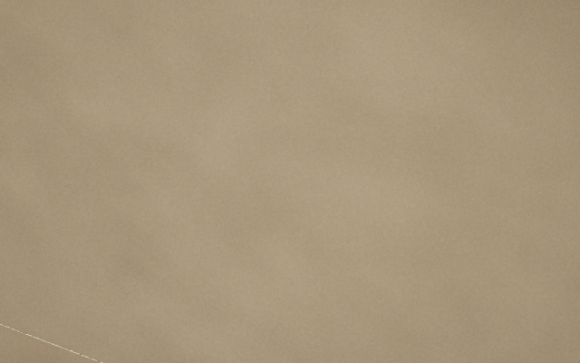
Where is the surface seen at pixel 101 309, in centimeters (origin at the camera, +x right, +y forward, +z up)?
(-7.3, 57.5, -4.9)

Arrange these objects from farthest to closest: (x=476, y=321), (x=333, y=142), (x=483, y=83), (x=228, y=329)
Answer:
(x=228, y=329) → (x=476, y=321) → (x=333, y=142) → (x=483, y=83)

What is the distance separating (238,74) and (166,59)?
0.025 meters

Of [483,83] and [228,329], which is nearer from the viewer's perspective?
[483,83]

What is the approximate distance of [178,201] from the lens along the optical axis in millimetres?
507

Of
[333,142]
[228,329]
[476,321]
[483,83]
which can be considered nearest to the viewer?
[483,83]

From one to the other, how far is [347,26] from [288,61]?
0.027m

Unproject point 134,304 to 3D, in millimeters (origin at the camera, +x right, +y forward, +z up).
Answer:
(-59, 563, -46)

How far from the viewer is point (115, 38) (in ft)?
1.521

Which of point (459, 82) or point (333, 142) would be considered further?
point (333, 142)

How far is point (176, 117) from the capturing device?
47.7 centimetres

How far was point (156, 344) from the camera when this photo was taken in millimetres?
576

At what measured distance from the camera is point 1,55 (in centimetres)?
49.4

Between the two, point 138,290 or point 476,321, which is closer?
point 476,321

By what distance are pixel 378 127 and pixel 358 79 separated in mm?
18

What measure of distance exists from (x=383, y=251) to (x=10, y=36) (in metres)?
0.140

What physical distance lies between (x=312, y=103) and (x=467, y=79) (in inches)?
2.13

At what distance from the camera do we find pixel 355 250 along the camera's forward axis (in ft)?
1.591

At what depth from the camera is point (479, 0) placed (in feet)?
1.285

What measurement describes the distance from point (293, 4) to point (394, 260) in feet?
0.332

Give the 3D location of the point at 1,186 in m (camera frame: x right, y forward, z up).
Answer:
(-0.106, 0.547, -0.002)

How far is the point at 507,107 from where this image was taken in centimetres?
41.4

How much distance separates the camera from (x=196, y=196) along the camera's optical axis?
19.73 inches
